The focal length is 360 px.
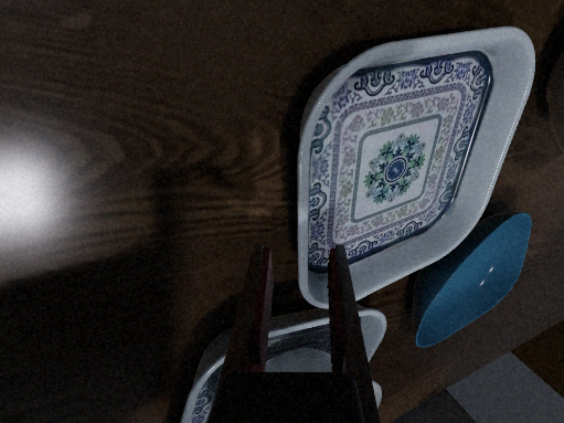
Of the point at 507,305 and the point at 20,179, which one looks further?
the point at 507,305

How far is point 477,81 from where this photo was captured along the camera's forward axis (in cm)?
19.8

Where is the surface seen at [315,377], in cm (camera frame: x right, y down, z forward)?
(0.6, 2.8, 6.1)

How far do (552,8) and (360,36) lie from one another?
14.1 cm

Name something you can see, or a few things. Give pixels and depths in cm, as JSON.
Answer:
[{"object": "patterned square plate", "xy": [400, 212], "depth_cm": 23.0}, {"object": "blue square dish", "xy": [463, 279], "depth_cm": 34.3}]

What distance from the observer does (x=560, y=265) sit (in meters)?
0.509

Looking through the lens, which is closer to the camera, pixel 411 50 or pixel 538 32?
pixel 411 50

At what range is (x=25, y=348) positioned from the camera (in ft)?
0.528

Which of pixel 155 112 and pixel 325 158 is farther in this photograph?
pixel 325 158

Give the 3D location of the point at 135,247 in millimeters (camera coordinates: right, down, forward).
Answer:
(-62, 16, 159)

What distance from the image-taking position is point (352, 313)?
0.374 feet

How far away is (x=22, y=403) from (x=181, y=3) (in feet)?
0.612

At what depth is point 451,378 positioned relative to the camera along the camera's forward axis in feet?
1.775

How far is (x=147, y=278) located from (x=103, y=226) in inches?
1.38

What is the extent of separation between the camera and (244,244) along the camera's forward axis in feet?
0.617

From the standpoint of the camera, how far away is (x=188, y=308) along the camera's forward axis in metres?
0.193

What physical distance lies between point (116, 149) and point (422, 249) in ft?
0.654

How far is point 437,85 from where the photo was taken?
0.608 feet
